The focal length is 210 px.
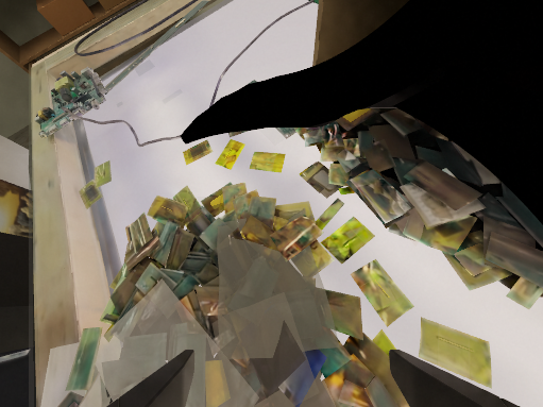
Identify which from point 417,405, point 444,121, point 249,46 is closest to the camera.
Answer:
point 444,121

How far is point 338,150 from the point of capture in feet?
0.737

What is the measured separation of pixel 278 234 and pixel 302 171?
0.084 metres

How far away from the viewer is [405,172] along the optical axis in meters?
0.189

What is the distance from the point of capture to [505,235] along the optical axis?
0.539 feet

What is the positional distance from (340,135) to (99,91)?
1.494 feet

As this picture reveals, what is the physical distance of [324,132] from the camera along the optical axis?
0.225 meters

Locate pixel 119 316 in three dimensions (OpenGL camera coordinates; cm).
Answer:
(-14.8, -10.6, -19.7)

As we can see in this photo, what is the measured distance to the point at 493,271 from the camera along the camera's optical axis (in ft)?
0.551

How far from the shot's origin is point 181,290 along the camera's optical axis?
0.195 meters

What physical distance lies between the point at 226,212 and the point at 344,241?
124 mm

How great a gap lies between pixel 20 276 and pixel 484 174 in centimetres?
63.2

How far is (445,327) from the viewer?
0.174 meters

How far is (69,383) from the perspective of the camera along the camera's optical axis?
17.7 cm

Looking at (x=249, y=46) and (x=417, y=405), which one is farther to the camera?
(x=249, y=46)

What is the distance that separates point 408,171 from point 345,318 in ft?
0.438

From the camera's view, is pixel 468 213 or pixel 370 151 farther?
pixel 370 151

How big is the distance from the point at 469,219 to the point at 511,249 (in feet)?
0.100

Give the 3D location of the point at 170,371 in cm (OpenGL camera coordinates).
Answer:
(-3.7, -5.9, -7.6)

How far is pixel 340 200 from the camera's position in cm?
22.1

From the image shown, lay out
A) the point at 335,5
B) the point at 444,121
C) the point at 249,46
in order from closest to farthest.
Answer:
the point at 444,121
the point at 335,5
the point at 249,46

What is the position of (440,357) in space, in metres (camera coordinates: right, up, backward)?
(0.120, -0.109, -0.168)
